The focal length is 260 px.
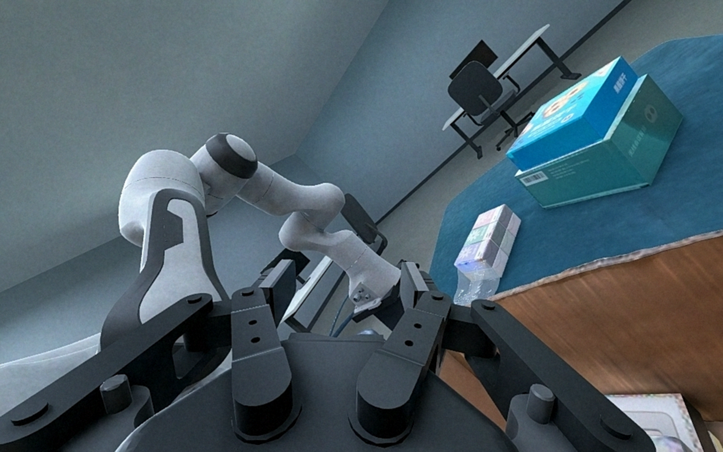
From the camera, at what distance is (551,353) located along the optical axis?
77 mm

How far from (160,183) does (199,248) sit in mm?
168

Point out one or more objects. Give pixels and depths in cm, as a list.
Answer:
- blue cookie box [548, 136]: 41.8 cm

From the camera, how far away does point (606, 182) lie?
0.41 meters

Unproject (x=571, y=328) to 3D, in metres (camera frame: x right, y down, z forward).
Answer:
(0.153, 0.075, 0.189)

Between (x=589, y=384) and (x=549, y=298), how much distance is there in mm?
142

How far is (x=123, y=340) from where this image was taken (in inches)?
3.08

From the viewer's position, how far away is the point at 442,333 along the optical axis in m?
0.09

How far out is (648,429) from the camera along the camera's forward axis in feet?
0.59

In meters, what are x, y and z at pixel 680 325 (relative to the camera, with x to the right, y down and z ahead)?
(0.190, 0.059, 0.154)

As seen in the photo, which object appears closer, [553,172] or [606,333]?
[606,333]

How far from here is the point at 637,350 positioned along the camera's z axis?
0.577 feet

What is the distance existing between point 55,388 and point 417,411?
3.39 inches

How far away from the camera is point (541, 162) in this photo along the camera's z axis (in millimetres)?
458

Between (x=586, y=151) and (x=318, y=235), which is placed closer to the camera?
(x=586, y=151)

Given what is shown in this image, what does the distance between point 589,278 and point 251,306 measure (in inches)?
7.85

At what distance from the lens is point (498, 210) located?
21.61 inches

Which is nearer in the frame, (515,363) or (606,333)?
(515,363)
